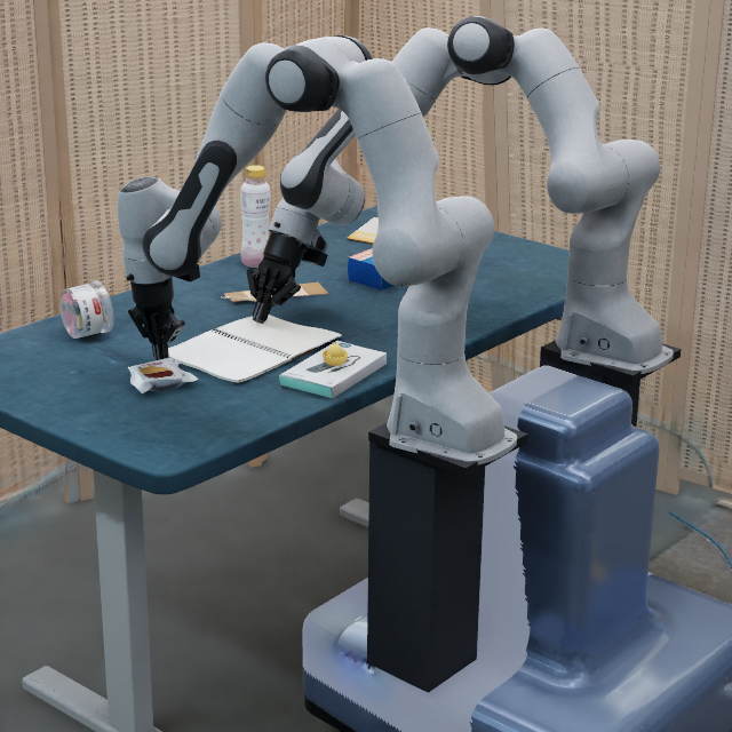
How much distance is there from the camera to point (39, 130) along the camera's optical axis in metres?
3.66

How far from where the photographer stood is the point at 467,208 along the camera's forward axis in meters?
2.55

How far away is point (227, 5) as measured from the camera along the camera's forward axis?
3764 millimetres

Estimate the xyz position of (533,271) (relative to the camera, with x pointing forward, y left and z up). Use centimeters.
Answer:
(344.0, -36.2, 20.4)

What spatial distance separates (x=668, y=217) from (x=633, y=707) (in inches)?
60.08

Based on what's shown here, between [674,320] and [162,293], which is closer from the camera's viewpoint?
[162,293]

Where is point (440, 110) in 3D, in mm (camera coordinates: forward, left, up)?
(4167, -196, 668)

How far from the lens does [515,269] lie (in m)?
3.45

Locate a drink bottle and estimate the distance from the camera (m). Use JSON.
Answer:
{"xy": [255, 203], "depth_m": 3.375}

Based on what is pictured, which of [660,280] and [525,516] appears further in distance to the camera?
[660,280]

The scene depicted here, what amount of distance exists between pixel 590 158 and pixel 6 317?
1588 millimetres

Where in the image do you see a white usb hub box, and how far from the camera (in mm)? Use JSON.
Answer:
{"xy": [360, 364], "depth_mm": 2898}

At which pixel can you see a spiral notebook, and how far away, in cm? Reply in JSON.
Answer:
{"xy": [275, 340], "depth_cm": 303.1}

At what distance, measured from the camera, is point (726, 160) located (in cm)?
376.4

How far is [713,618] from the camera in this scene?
3.00m

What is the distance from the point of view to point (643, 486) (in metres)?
2.82

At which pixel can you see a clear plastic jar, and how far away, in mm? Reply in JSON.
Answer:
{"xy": [88, 305], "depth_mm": 3011}

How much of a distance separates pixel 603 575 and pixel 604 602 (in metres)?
0.06

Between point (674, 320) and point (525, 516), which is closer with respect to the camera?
point (525, 516)

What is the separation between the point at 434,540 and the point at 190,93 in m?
1.58

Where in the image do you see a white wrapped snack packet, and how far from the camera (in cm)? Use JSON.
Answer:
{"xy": [172, 373], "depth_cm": 284.9}

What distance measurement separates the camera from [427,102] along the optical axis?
9.778 ft
